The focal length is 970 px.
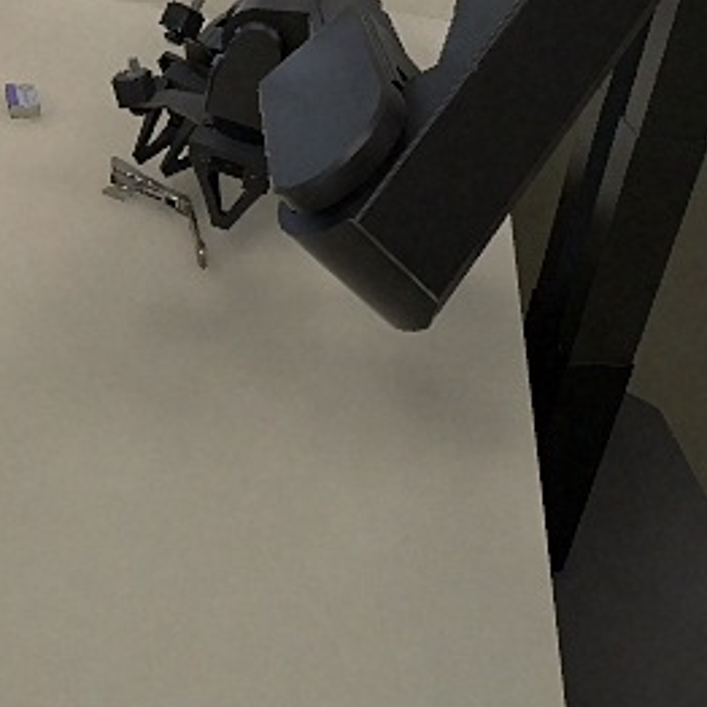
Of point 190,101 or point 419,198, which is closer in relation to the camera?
point 419,198

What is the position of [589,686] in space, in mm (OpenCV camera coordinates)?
(278, 388, 1143)

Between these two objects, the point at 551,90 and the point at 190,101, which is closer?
the point at 551,90

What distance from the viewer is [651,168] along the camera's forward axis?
0.896 meters

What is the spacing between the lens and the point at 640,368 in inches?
80.22

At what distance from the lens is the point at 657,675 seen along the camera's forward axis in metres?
1.162

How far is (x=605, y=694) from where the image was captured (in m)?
1.136

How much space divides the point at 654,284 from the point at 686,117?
0.624 feet

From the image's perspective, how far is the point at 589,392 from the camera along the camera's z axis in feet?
3.516

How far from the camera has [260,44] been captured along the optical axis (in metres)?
0.697

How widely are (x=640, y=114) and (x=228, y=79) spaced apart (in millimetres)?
390

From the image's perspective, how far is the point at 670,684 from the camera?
115.5 cm

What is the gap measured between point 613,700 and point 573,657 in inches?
2.65

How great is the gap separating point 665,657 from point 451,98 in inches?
36.73

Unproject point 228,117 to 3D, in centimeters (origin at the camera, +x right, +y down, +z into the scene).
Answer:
(-9.4, -17.9, 73.6)

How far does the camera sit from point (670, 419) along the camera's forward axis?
1.916m
